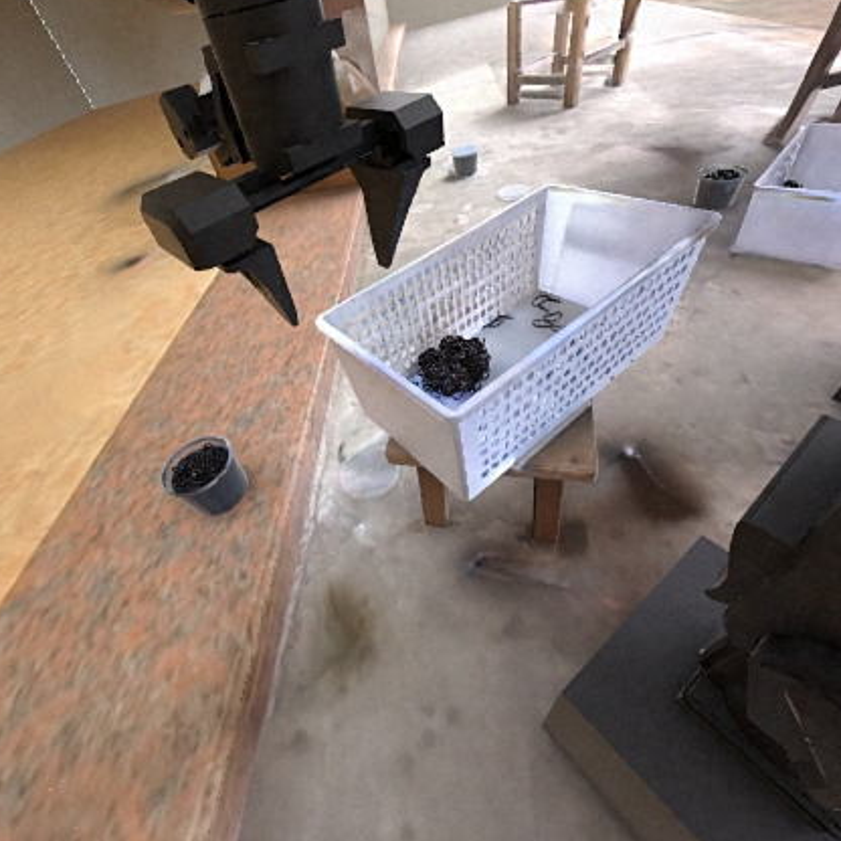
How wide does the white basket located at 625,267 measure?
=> 0.185 meters
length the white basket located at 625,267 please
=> 0.300 meters
